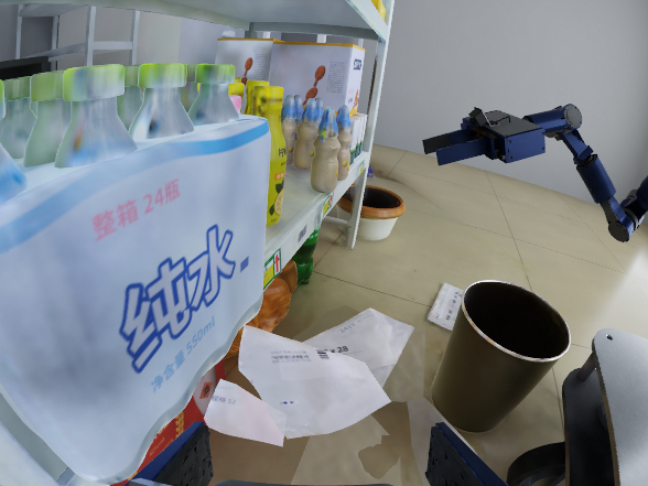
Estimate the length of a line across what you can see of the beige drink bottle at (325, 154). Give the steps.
Physical span ~ 16.1 cm
Edge pixels: (322, 192), (330, 111)
Span in the image = sqrt((330 - 322)**2 + (192 - 111)**2) = 81 px
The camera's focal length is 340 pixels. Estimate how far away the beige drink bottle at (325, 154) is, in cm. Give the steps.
Depth = focal length * physical span / span in the image = 340 * 16.1 / 81 = 67.6 cm
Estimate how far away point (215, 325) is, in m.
0.237
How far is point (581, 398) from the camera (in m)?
0.342
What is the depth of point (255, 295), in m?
0.302
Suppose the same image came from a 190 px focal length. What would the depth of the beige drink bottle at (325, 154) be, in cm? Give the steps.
Depth = focal length * physical span / span in the image = 190 * 16.1 / 81 = 37.8 cm
